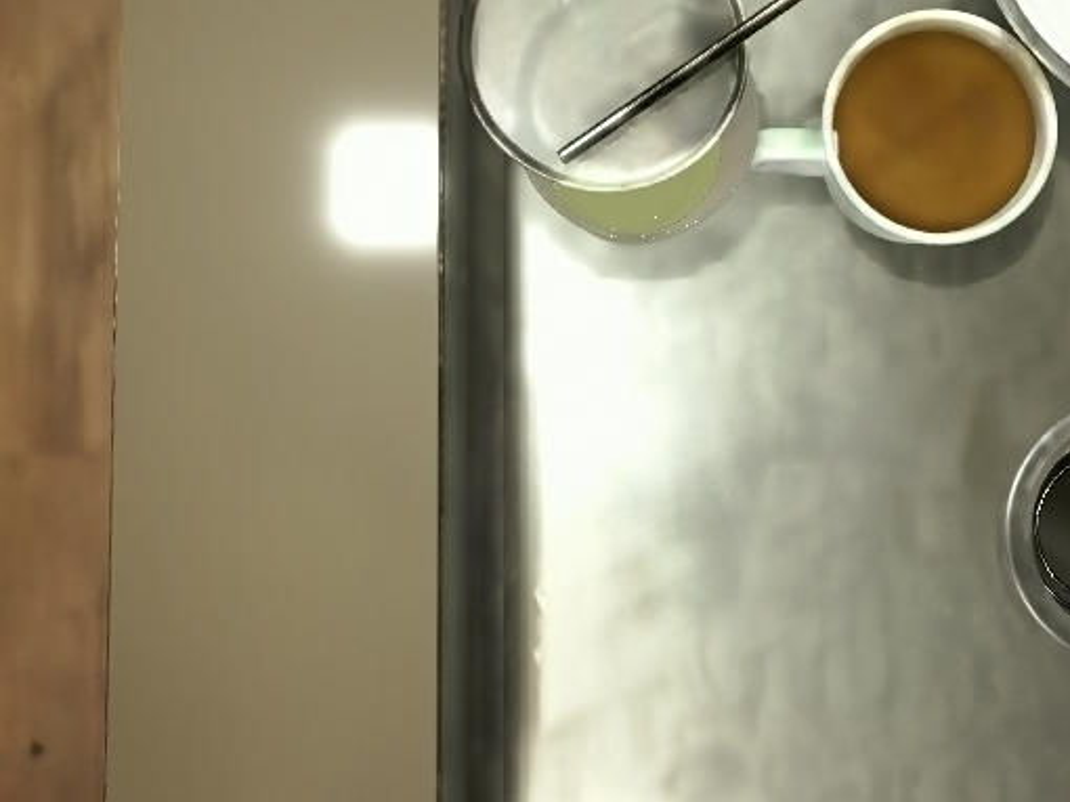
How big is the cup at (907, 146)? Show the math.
Physical size ≈ 9.0 cm
Endpoints: (864, 228), (978, 16)
Size in pixels = √((978 - 864)² + (228 - 16)²) = 241 px
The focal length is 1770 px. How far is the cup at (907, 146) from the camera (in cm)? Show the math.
Depth = focal length × physical size / size in pixels = 1770 × 9.0 / 241 = 66.1 cm
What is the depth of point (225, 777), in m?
0.513
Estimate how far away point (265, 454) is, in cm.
52.2
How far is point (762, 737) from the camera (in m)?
0.704
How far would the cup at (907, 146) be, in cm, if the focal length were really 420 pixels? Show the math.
Depth = focal length × physical size / size in pixels = 420 × 9.0 / 241 = 15.7 cm
